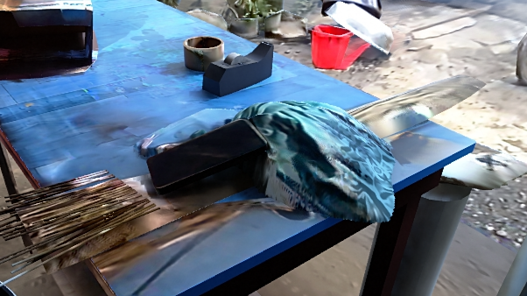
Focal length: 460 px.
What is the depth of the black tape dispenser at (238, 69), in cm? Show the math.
True size ≈ 7.1 cm
Opposite edges: (232, 52), (245, 88)
Size in the image = √((245 − 232)² + (88 − 52)²) = 38 px
Distance from the camera = focal length × true size ÷ size in the image = 460 × 7.1 ÷ 38 = 85.9 cm
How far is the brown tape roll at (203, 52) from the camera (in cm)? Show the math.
True size ≈ 8.2 cm
Opposite edges: (184, 53), (224, 53)
Size in the image = 224 − 184 = 40 px
Distance from the camera = focal length × true size ÷ size in the image = 460 × 8.2 ÷ 40 = 94.3 cm
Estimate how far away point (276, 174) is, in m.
0.578
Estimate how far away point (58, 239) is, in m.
0.486
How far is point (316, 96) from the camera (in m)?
0.864
